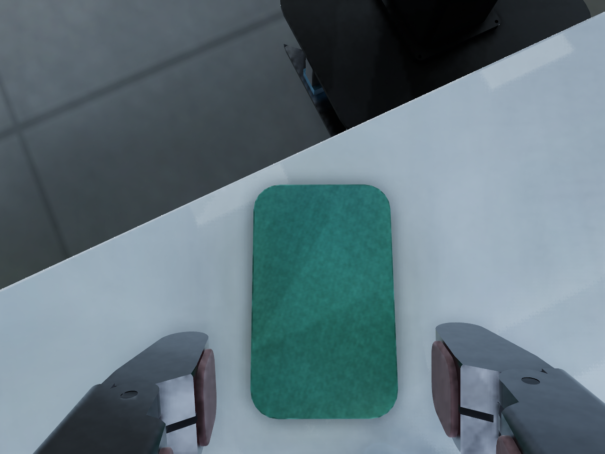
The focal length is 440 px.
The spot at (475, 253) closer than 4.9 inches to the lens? No
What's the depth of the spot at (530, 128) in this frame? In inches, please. 10.0 inches
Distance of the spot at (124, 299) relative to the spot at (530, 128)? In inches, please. 9.8 inches
